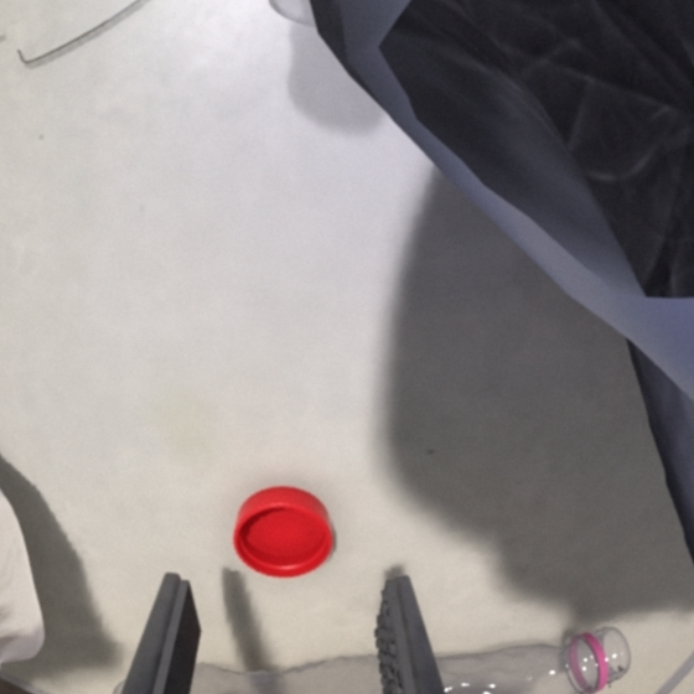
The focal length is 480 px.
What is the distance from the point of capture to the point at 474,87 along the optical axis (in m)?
0.040

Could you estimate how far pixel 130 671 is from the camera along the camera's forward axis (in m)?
0.078

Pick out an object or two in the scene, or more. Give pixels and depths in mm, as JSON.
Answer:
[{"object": "red plastic bottle cap", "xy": [263, 538], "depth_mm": 151}]

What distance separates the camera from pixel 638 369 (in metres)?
0.061

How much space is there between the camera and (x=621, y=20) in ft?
0.395

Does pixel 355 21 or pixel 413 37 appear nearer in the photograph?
pixel 355 21

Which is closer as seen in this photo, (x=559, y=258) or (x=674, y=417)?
(x=559, y=258)

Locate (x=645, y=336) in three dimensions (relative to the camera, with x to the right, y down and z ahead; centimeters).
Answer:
(1.1, 0.0, 1.6)

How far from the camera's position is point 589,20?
4.71 inches

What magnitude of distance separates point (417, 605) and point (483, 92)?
106mm

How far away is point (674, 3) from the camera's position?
0.159 feet

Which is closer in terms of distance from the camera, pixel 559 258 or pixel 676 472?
pixel 559 258

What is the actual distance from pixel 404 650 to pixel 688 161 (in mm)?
176

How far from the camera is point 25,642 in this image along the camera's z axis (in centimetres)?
13.0

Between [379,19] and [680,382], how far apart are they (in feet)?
0.061

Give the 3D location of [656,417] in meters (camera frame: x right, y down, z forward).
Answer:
(0.040, 0.010, 0.053)

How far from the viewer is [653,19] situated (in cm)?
12.1
